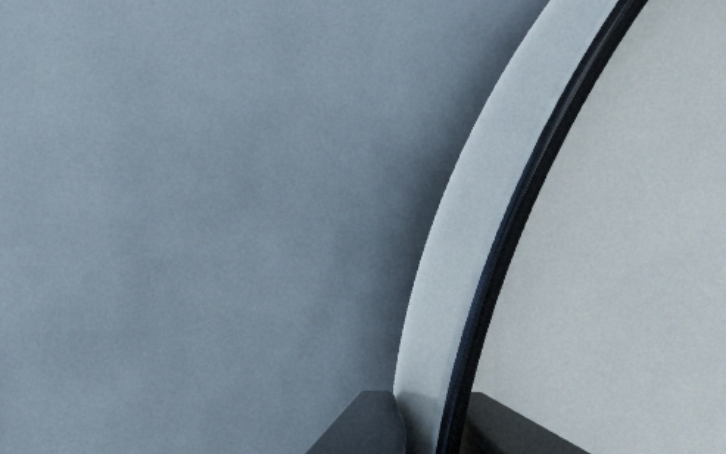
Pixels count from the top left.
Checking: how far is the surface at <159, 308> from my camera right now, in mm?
110 mm.
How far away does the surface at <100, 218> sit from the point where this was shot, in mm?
Around 104 mm.
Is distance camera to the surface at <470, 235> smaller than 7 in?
Yes.
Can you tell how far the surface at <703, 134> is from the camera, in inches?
About 5.4 in from the camera.
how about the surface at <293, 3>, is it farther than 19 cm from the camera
No.
